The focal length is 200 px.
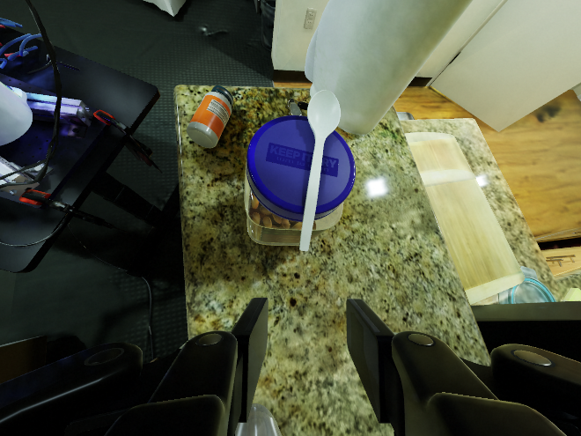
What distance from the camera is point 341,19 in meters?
0.319

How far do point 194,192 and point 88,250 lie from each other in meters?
1.238

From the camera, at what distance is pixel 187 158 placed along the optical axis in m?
0.366

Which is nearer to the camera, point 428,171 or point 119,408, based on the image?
point 119,408

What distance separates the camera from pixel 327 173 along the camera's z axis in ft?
0.668

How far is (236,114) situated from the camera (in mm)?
411

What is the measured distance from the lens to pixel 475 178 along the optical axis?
1.972 ft

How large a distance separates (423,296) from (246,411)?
0.420 meters

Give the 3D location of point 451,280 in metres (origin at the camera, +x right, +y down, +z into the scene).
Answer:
(0.317, 0.122, 0.386)

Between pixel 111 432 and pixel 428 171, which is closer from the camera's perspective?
pixel 111 432

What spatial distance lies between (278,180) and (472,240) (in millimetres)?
618

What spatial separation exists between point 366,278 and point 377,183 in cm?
19.8

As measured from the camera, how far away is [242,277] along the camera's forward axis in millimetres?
325

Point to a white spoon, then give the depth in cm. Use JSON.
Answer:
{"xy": [327, 122], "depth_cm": 21.8}

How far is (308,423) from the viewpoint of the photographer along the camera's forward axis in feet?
0.931

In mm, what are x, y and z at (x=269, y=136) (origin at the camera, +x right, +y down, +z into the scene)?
(-20, -81, 204)

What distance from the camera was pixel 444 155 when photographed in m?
0.606

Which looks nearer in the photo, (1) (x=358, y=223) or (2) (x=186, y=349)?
(2) (x=186, y=349)
